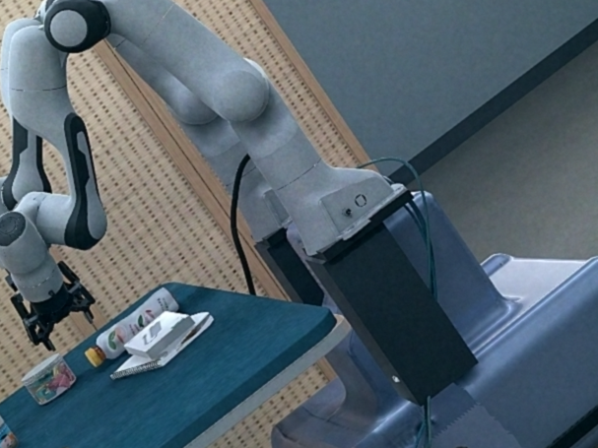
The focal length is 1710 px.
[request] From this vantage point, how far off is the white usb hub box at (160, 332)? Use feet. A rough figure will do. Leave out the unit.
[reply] 11
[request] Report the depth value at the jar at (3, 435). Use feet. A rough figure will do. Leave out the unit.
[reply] 11
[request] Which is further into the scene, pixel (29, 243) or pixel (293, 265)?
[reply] pixel (293, 265)
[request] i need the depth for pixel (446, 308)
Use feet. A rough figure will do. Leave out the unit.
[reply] 11
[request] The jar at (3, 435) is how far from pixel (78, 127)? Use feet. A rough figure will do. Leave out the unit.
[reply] 2
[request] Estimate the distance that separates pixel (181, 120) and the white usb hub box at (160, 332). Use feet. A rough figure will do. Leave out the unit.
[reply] 2
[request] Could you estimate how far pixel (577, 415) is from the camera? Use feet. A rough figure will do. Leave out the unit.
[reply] 11
